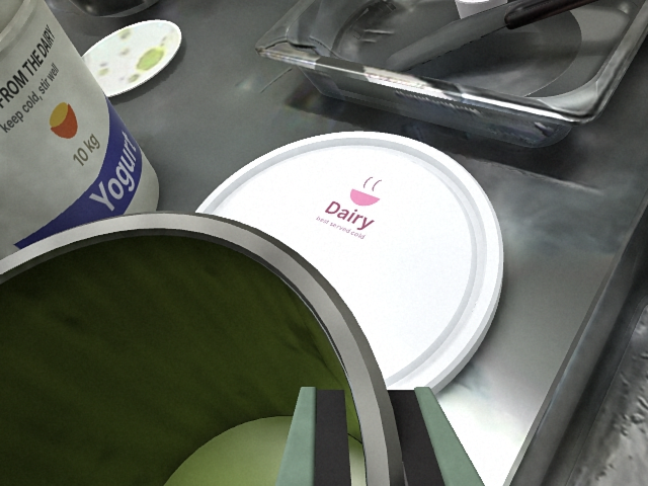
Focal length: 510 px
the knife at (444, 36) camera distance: 52 cm
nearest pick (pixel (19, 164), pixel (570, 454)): Pixel (19, 164)
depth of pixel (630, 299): 57 cm
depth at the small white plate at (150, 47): 71 cm
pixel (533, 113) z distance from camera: 36 cm
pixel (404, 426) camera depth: 12 cm
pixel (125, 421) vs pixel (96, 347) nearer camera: Pixel (96, 347)
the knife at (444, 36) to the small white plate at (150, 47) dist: 42 cm
